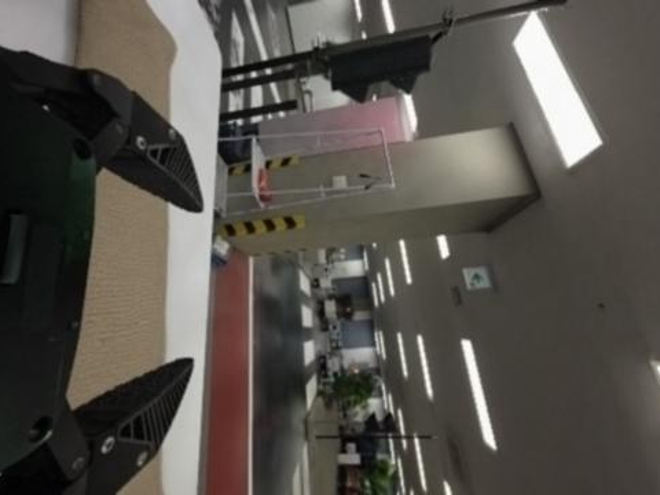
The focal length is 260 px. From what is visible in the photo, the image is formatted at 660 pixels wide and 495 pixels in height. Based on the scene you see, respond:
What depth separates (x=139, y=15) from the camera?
1.213 feet

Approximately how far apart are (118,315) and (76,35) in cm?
35.0

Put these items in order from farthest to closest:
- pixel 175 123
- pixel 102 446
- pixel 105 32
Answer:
pixel 175 123, pixel 105 32, pixel 102 446

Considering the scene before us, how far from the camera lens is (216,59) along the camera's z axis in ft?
2.26

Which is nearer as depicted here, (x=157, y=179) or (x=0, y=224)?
(x=0, y=224)

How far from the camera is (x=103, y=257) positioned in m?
0.27

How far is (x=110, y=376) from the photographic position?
10.55 inches

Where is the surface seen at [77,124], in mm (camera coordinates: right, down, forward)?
(-98, -46, 82)

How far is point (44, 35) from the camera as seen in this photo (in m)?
0.23

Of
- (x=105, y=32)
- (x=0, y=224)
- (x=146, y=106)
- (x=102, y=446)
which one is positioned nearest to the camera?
(x=0, y=224)

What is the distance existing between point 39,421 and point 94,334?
0.29 metres

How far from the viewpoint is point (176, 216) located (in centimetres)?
43.6

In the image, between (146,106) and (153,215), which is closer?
(146,106)

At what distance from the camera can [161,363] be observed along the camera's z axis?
0.35 m

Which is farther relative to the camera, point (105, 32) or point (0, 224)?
point (105, 32)

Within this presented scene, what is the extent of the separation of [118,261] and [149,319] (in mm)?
96

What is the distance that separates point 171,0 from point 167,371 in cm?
72.9

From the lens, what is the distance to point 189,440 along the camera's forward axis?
0.41 metres

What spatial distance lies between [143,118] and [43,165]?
0.206 feet

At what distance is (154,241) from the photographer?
13.99 inches

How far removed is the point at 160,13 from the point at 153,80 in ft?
0.59

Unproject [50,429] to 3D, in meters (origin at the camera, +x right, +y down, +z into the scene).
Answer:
(-0.069, 0.043, 0.052)

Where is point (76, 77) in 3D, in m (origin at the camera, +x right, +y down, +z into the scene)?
(-0.088, -0.056, 0.073)
